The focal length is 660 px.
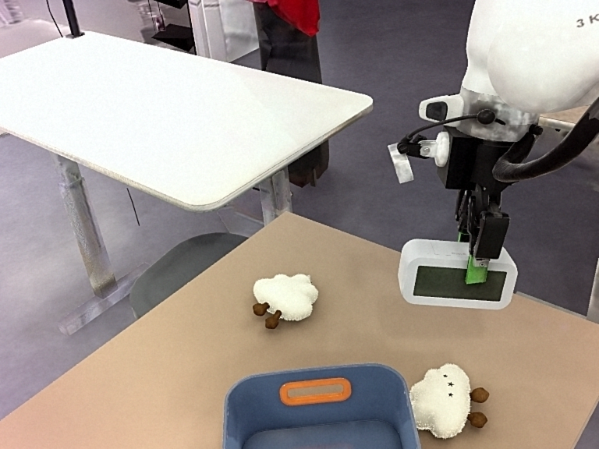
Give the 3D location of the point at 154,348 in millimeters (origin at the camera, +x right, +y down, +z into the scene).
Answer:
(-206, 176, 945)

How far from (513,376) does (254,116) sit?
968 millimetres

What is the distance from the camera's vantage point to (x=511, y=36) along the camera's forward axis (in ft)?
1.877

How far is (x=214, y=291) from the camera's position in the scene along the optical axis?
1.039m

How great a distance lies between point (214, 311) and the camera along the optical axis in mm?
1000

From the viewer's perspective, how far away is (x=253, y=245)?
3.723 ft

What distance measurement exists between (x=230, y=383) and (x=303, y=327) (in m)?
0.139

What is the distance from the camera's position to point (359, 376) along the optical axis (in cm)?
75.9

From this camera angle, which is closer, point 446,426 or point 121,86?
point 446,426

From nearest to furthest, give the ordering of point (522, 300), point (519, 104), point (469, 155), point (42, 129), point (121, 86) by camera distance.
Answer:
point (519, 104), point (469, 155), point (522, 300), point (42, 129), point (121, 86)

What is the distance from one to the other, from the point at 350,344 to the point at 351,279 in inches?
5.63

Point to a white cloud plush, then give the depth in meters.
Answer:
[300, 292], 0.961 meters

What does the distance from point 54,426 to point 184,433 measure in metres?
0.171

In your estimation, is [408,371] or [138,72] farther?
[138,72]

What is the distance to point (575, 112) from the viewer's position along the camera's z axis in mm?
1688

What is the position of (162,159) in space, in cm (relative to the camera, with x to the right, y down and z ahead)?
(-30.1, -14.3, 146.0)

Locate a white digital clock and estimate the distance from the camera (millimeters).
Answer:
(421, 275), 800 millimeters

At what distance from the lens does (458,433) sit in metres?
0.780

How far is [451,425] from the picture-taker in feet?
2.475
